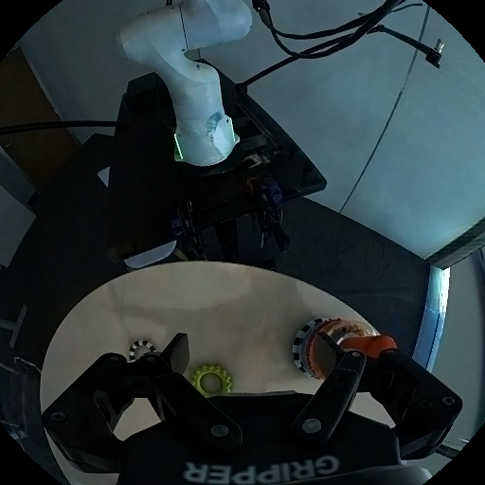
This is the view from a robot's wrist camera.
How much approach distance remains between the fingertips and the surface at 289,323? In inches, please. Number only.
7.9
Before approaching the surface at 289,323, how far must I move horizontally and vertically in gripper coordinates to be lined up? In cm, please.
7.6 right, then 6.4 down
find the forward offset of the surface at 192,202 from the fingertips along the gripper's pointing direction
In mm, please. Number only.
356
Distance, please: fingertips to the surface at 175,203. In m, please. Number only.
0.438
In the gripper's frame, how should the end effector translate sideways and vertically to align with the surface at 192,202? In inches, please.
5.1 left, then 7.2 up
